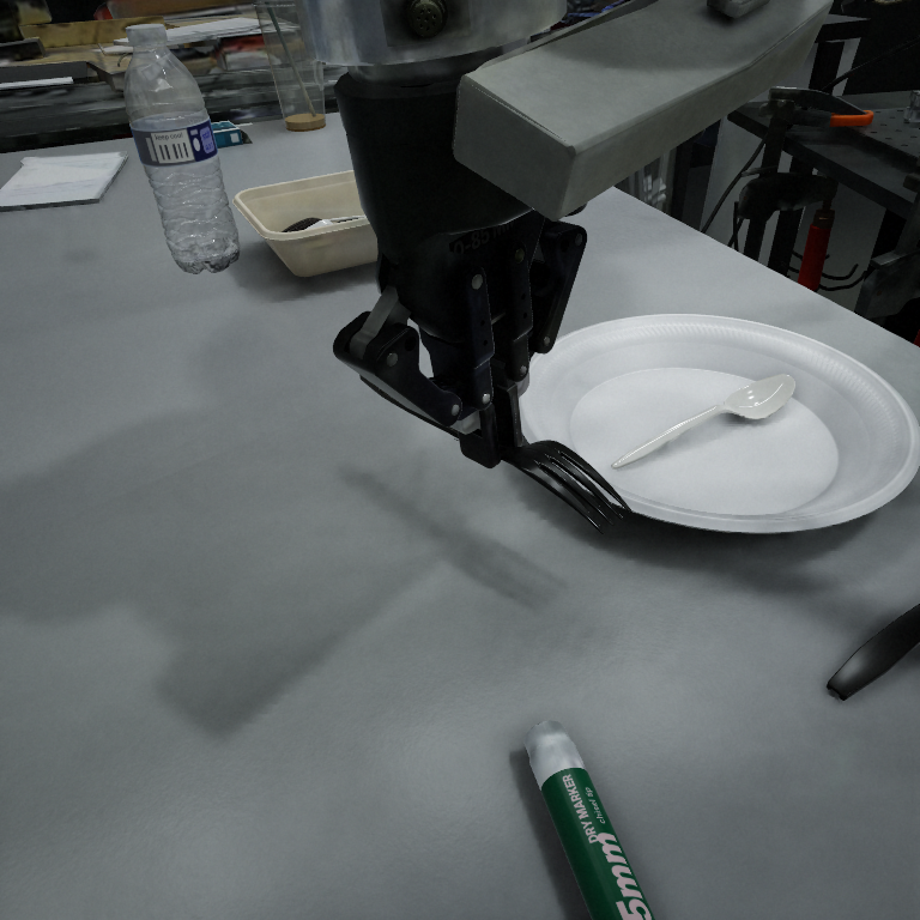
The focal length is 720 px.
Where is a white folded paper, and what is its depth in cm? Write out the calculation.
Position in the image: (68, 186)
Edges: (3, 185), (117, 175)
Size in pixels = √((117 − 3)² + (185 − 175)²) = 114 px
True size ≈ 13.9 cm
Depth = focal length × true size / size in pixels = 720 × 13.9 / 114 = 87.8 cm
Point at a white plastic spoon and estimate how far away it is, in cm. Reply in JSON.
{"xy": [763, 400], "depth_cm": 46.4}
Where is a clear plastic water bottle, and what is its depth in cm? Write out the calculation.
Position in the image: (162, 116)
Edges: (143, 167), (217, 148)
Size in pixels = √((217 − 143)² + (167 − 148)²) = 76 px
True size ≈ 6.3 cm
Depth = focal length × true size / size in pixels = 720 × 6.3 / 76 = 59.7 cm
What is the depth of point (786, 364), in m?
0.476
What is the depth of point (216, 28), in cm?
138.9
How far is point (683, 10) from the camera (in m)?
0.211
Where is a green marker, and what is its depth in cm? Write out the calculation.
Position in the image: (545, 746)
Edges: (559, 838), (608, 816)
Size in pixels = √((608 − 559)² + (838 − 816)²) = 54 px
True size ≈ 1.8 cm
Depth = focal length × true size / size in pixels = 720 × 1.8 / 54 = 24.0 cm
